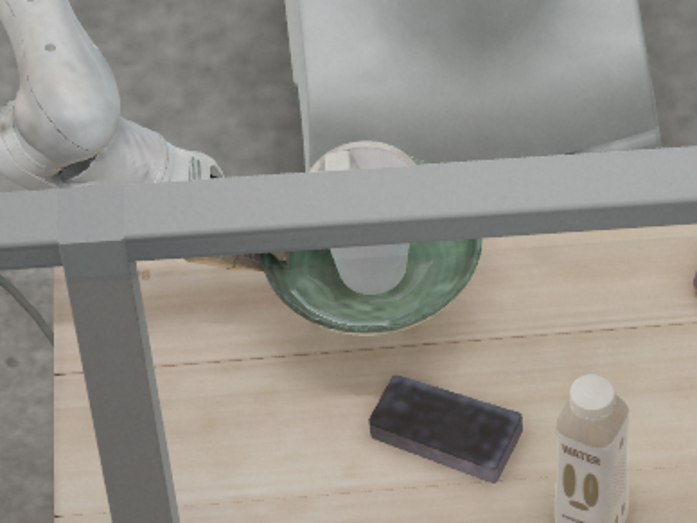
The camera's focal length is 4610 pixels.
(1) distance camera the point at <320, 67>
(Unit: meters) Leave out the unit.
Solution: 4.69
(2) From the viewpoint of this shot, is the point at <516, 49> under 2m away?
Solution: No.
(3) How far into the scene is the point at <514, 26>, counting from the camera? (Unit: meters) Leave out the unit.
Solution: 4.62
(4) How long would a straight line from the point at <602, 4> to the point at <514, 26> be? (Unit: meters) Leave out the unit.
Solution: 0.12
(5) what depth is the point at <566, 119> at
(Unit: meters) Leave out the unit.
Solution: 4.70
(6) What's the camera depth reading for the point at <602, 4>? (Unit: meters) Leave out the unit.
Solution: 4.70
